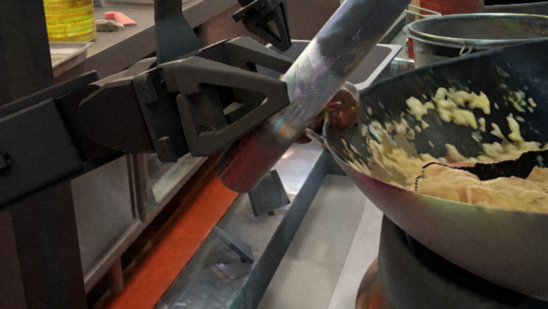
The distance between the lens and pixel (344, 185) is 1.12m.
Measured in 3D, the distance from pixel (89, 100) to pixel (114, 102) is 0.03m.
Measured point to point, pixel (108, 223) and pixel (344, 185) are 1.08m apart.
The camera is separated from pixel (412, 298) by 0.64m.
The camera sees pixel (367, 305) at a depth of 0.79m.
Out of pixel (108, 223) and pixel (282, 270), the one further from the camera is pixel (108, 223).
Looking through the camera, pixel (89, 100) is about 0.54m away.
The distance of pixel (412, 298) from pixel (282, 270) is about 0.27m.
